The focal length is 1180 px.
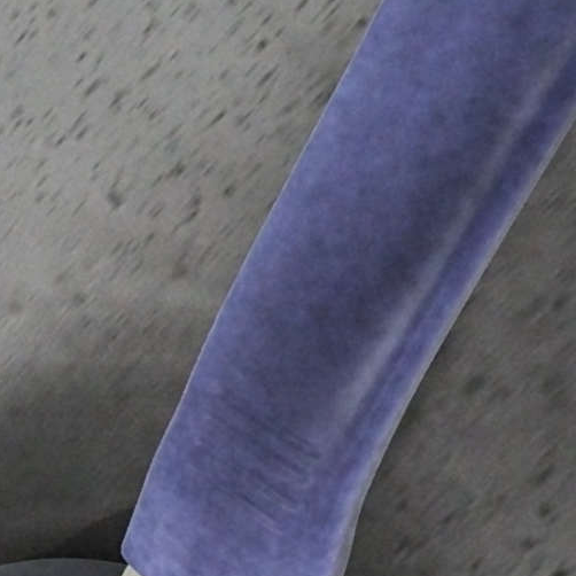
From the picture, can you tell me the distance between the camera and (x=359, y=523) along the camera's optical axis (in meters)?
0.249

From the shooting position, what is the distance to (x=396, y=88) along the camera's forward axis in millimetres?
153

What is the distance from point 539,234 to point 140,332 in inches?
3.50

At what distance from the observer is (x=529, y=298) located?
243mm

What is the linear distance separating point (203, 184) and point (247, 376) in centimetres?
11.0

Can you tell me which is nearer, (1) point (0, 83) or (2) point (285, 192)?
(2) point (285, 192)

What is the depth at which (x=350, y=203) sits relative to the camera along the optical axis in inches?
6.08

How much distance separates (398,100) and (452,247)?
0.066ft

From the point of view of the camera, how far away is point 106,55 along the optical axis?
0.896 ft

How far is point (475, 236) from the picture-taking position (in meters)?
0.151

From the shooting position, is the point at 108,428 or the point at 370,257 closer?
the point at 370,257

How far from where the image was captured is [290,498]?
163 mm

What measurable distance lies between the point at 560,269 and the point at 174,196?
0.085 meters

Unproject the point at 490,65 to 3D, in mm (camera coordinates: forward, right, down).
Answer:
(150, 25, -28)

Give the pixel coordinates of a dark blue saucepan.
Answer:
[317,316]

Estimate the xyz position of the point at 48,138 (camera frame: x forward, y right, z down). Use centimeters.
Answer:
(27.6, -5.7, -3.6)

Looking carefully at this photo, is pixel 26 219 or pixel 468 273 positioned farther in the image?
pixel 26 219

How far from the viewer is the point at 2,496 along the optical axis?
272mm
